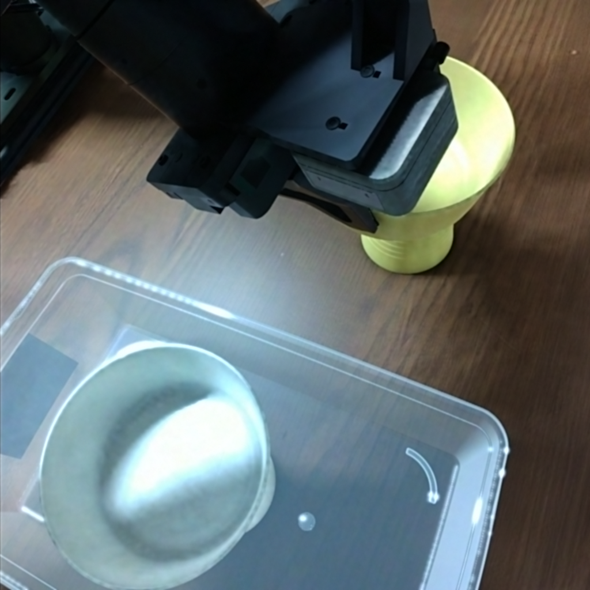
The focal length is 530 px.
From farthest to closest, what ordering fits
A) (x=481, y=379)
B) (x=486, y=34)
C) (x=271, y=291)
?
(x=486, y=34), (x=271, y=291), (x=481, y=379)

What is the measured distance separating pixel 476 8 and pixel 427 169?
487 millimetres

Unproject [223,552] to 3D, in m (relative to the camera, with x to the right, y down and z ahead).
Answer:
(-0.032, 0.117, 0.243)

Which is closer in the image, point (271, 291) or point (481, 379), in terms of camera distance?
point (481, 379)

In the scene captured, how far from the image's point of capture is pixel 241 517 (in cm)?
28.8

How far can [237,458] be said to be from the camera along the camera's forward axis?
0.30 m

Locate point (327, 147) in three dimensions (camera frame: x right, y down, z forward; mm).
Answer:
(10, -44, 161)

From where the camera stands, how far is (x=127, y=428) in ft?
1.05

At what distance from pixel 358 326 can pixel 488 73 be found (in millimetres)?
291

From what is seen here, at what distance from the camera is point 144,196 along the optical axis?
1.678 ft

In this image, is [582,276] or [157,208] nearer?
[582,276]

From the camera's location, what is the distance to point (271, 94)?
0.585ft

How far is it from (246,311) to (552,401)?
241 millimetres

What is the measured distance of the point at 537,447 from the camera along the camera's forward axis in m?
0.37

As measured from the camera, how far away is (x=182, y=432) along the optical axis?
31.5 cm

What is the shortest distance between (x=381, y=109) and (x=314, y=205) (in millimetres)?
120

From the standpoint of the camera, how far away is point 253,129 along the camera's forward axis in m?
0.18
